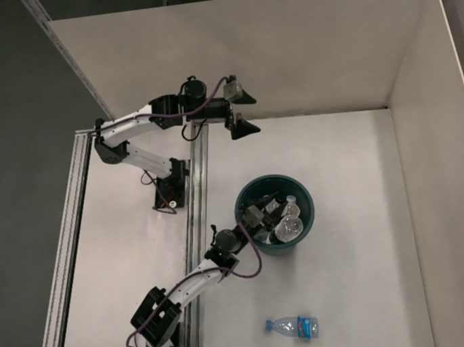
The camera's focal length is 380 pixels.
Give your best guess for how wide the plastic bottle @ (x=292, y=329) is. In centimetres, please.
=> Approx. 6.4 cm
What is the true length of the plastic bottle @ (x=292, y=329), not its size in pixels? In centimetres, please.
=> Approx. 15.2 cm
